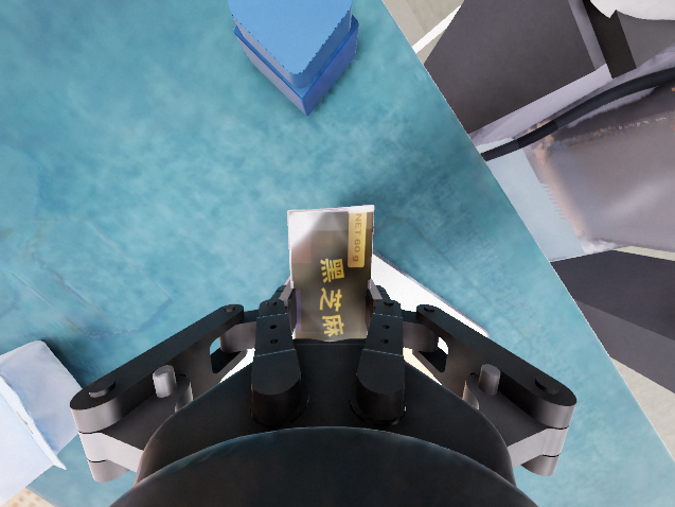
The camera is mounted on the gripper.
The estimated depth of the point at (627,476) from the camera is 31.0 centimetres.
Of the point at (59,269) and the point at (585,392), the one sitting further away is the point at (585,392).
Looking at the point at (25,383) and the point at (160,444), what sits nearer the lens is the point at (160,444).
Along the optical axis, the point at (588,151) is offset behind the point at (402,58) by 9.3 centimetres.
The point at (402,58) lies at a distance from the point at (59,269) of about 39.9 centimetres.
